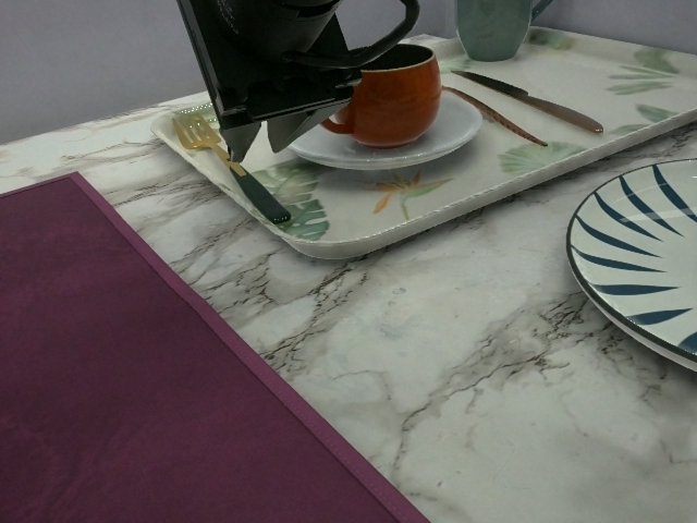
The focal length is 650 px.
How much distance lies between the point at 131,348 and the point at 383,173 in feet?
0.72

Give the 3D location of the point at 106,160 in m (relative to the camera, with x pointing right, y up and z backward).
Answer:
(-0.203, 0.084, -0.540)

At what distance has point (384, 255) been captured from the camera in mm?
374

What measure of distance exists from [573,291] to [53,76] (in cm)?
52.9

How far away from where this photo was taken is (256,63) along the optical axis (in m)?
0.32

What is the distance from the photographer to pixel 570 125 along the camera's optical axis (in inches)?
19.97

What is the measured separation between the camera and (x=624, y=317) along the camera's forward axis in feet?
0.88

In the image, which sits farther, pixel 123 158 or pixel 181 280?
pixel 123 158

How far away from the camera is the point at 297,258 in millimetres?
379

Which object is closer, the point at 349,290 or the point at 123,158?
the point at 349,290

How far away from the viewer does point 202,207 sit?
0.45 metres

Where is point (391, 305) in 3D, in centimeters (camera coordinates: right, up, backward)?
(2.2, -2.3, -33.2)

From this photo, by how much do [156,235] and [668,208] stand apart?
0.31 m

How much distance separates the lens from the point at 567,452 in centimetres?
24.3

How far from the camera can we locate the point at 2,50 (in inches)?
23.16

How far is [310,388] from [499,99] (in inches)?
15.04

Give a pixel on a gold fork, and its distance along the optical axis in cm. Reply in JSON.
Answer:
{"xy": [260, 192], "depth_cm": 43.6}

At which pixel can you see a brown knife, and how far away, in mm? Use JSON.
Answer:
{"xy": [595, 125], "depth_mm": 489}

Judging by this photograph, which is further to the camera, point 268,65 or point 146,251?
point 146,251
